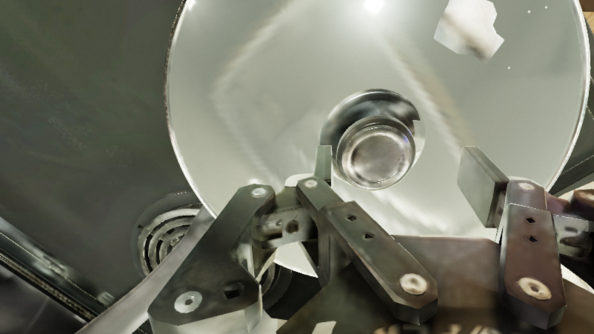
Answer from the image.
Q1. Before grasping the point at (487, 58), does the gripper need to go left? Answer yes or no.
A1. No.

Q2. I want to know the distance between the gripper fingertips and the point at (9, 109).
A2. 354 millimetres.

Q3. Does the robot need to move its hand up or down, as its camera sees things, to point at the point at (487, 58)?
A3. Up.

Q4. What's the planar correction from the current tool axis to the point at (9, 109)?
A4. Left 331 millimetres, down 16 millimetres.

